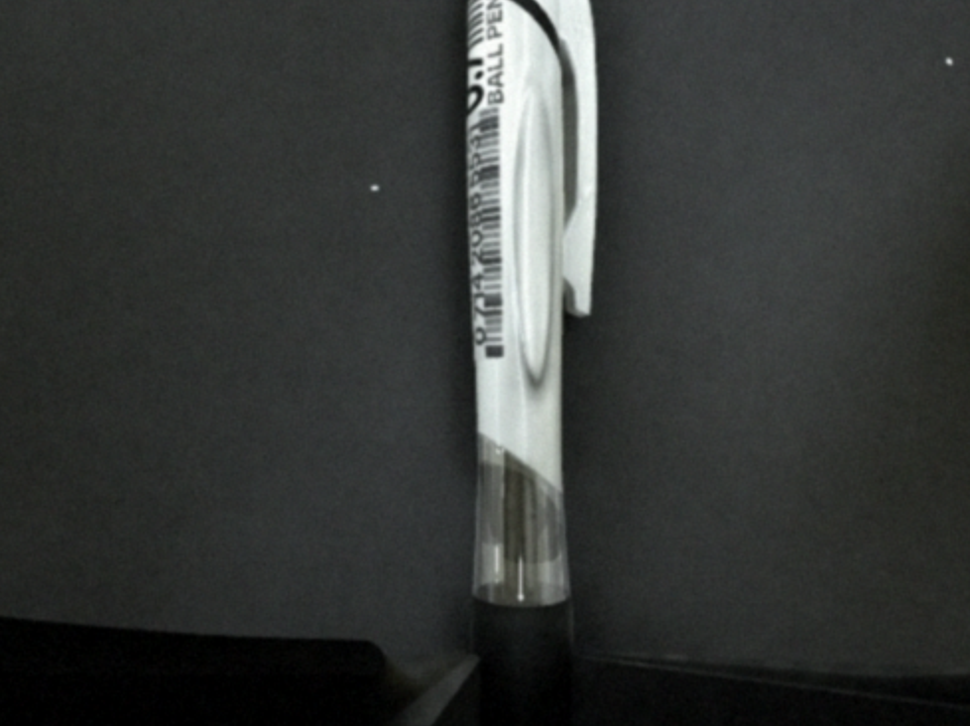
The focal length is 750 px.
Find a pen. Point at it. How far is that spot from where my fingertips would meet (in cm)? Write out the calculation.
Where the fingertips would meet: at (515, 691), depth ≈ 8.0 cm
Pen: at (514, 340), depth ≈ 7.7 cm
Forward = object depth - fingertip depth = 7.7 - 8.0 = -0.3 cm
Right of the fingertips ≈ 0.0 cm
Down from the fingertips ≈ -3.8 cm
Straight-line distance = √(forward² + right² + down²) = √((-0.3)² + 0.0² + (-3.8)²) = 3.8 cm
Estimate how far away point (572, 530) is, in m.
0.085
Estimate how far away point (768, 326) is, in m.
0.088
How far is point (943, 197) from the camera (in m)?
0.090
